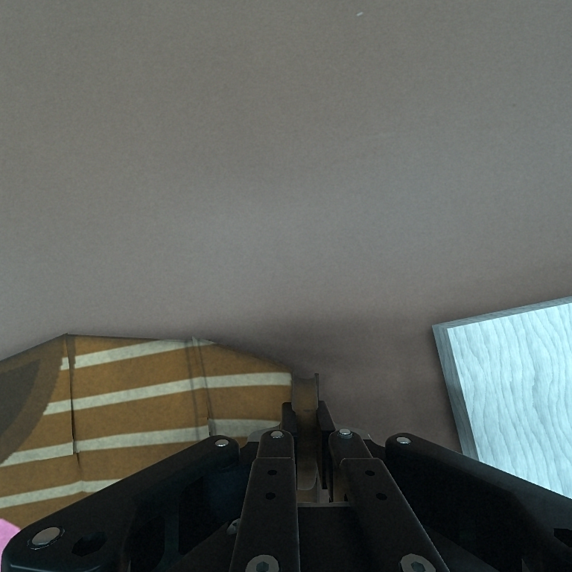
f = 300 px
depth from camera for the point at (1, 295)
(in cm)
20.2 centimetres.
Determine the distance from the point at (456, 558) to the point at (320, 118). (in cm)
21.0 centimetres.
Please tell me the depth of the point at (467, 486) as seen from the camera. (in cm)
7.9 centimetres.
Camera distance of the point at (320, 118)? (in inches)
7.6 inches.
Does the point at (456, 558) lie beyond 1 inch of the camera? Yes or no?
Yes.
